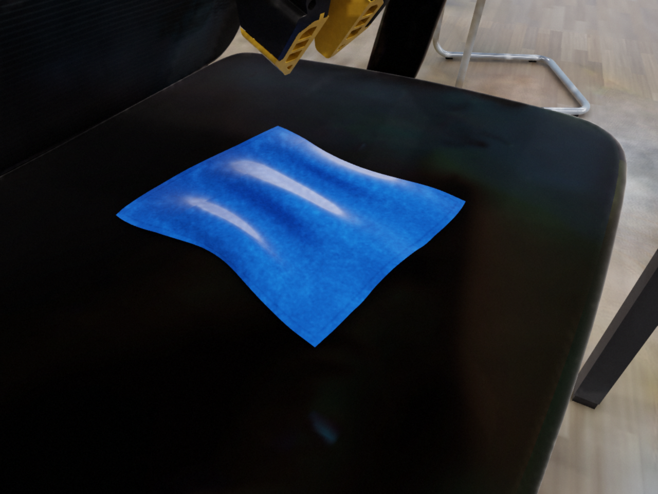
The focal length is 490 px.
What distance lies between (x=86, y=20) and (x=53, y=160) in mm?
123

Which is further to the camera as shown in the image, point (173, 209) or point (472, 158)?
point (472, 158)

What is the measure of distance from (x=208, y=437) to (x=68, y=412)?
0.231 ft

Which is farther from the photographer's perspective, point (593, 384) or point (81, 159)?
point (593, 384)

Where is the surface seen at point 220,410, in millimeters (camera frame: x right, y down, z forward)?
(-53, 80, 238)

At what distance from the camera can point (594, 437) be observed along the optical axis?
82.4cm

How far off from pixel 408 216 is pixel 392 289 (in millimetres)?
69

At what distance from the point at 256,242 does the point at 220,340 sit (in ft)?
0.265

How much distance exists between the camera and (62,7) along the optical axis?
390mm

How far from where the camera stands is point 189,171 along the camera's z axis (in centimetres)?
40.0

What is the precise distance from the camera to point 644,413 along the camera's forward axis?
858 millimetres

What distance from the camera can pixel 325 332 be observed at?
272mm

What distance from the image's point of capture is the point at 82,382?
248 millimetres

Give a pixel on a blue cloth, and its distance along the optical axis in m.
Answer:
[333,223], 0.341 m

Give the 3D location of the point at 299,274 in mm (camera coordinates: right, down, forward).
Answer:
(-19, 17, 307)

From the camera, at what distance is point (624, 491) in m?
0.758

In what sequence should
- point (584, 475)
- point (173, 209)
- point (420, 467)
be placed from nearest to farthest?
point (420, 467) → point (173, 209) → point (584, 475)

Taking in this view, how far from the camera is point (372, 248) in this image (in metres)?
0.324
